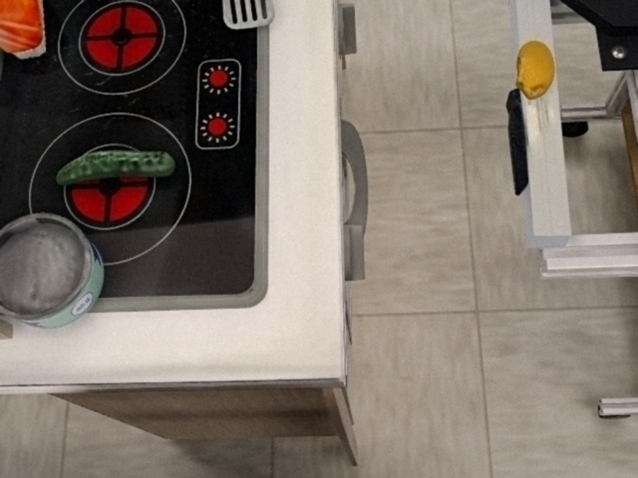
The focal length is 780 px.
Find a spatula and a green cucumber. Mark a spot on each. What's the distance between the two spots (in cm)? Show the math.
Spatula: at (226, 13), depth ≈ 54.4 cm
Green cucumber: at (98, 167), depth ≈ 49.8 cm
Difference in the image plane ≈ 13.5 cm
Depth difference = 54.4 - 49.8 = 4.6 cm
Straight-line distance = sqrt(difference in the image plane^2 + depth difference^2) = sqrt(13.5^2 + 4.6^2) = 14.3 cm
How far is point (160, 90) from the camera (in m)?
0.533
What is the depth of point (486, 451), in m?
1.092
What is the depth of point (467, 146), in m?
1.253
